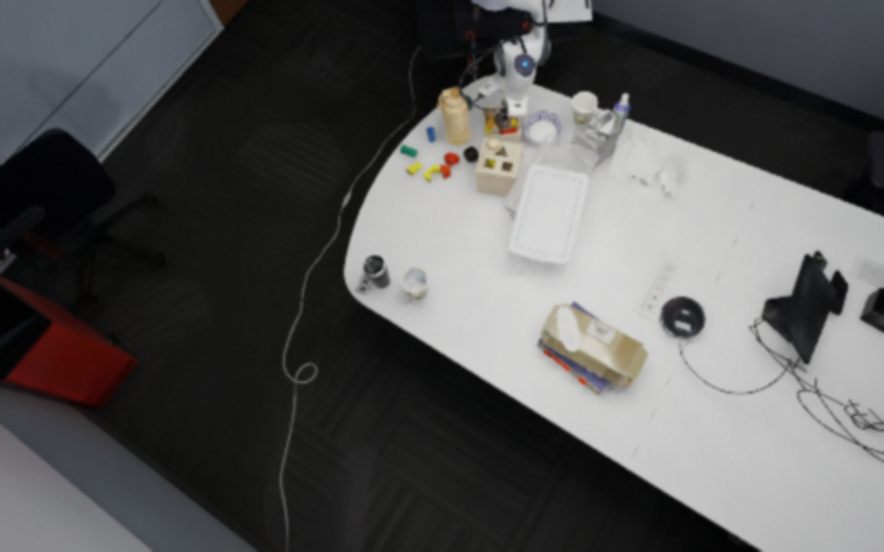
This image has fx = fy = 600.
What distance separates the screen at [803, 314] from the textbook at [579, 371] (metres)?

0.66 m

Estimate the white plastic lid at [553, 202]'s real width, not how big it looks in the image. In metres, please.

0.20 m

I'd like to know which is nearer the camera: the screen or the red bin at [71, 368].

The screen

